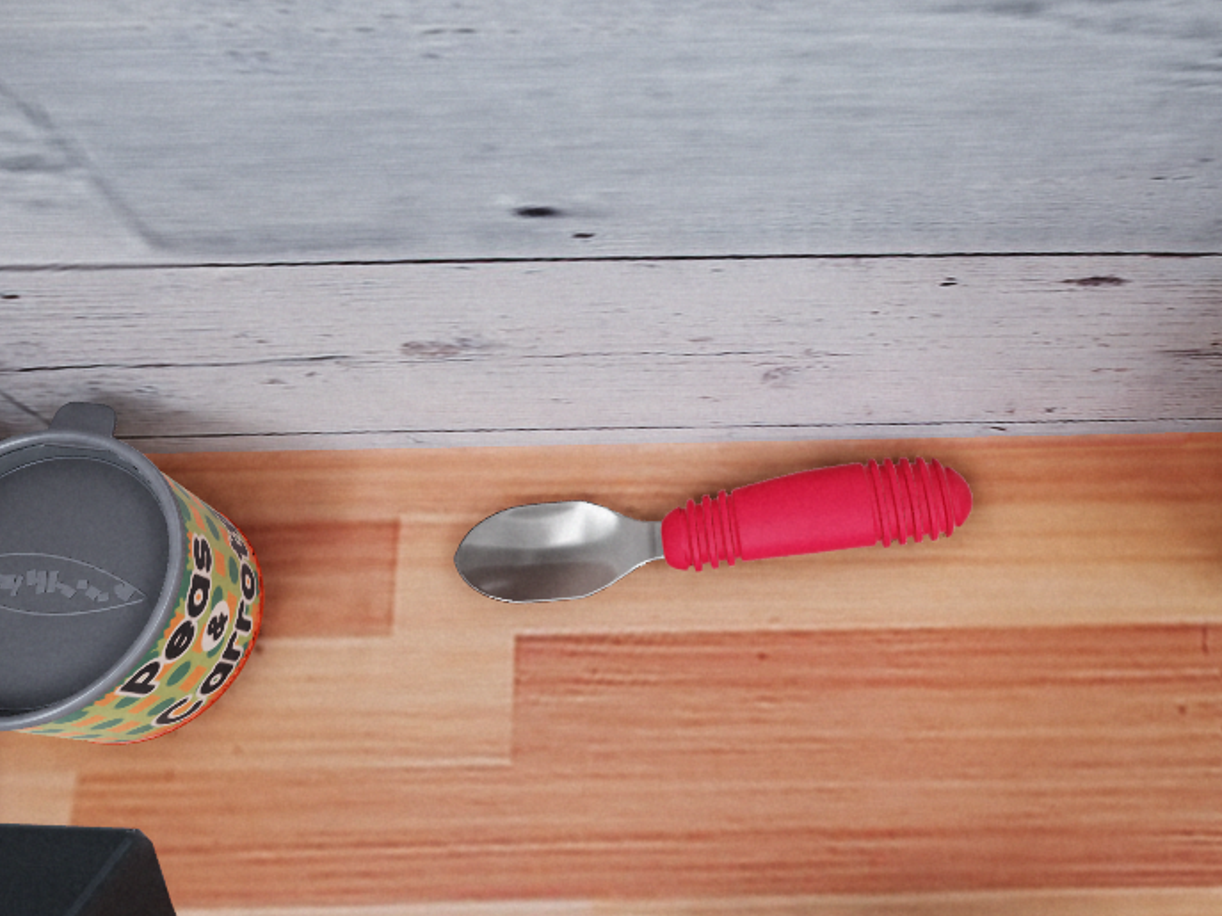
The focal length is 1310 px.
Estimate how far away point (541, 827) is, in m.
0.33
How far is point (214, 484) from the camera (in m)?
0.37
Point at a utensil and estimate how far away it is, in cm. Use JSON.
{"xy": [591, 546], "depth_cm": 35.6}
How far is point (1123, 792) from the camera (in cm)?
33.4
